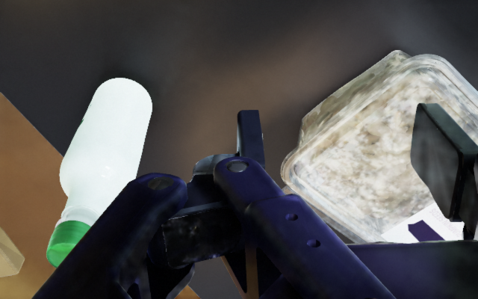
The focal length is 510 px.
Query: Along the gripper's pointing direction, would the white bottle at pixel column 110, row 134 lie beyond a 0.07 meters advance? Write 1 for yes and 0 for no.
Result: 1
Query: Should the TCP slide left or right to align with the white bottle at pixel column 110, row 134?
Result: left
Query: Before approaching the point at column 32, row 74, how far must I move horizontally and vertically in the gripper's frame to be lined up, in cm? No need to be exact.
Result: left 19 centimeters and down 5 centimeters
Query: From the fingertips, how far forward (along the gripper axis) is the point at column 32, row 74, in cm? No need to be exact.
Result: about 23 centimeters
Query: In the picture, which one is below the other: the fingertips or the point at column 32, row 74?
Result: the fingertips
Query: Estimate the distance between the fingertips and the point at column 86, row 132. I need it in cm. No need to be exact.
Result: about 21 centimeters
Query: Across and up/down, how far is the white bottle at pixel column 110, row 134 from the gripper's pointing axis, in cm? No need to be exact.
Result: left 12 centimeters and down 7 centimeters
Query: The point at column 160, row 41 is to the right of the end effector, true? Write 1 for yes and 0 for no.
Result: 0
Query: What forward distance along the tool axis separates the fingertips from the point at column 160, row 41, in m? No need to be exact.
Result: about 0.22 meters
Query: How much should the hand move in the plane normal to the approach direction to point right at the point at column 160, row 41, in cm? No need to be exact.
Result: left 9 centimeters and down 3 centimeters
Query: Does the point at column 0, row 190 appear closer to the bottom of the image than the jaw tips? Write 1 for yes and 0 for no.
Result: 1
